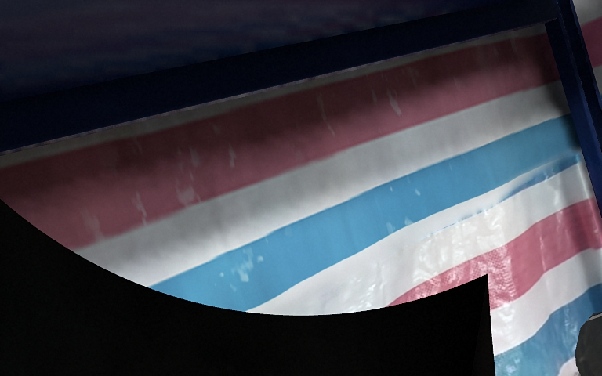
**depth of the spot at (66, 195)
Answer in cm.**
48.8

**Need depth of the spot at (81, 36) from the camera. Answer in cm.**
35.7

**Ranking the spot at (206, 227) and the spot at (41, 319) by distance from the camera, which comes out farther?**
spot at (206, 227)

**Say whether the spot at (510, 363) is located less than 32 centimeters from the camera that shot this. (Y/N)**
N

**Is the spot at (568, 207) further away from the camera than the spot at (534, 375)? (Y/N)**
Y

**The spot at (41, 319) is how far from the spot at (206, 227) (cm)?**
55.7

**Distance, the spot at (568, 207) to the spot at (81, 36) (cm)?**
77.4

